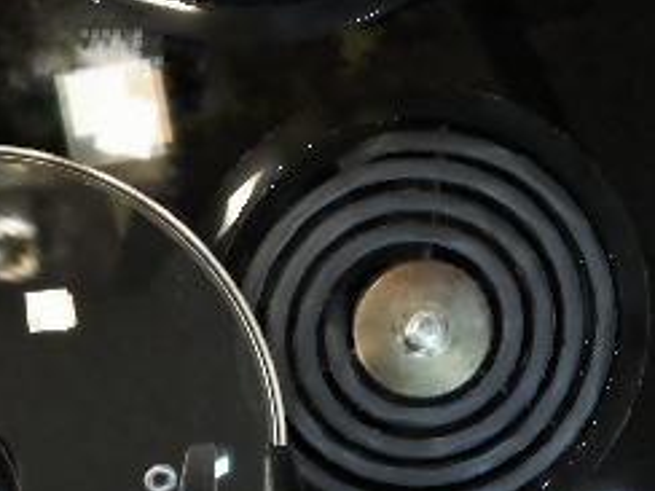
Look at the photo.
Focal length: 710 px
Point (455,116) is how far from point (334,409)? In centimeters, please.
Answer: approximately 12.1 cm
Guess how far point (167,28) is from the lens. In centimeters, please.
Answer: approximately 26.7 cm
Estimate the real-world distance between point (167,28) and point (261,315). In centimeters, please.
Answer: approximately 12.4 cm
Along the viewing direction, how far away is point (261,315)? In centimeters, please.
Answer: approximately 30.7 cm
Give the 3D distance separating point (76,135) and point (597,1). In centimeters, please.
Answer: approximately 20.7 cm
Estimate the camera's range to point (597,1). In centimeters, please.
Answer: approximately 29.3 cm
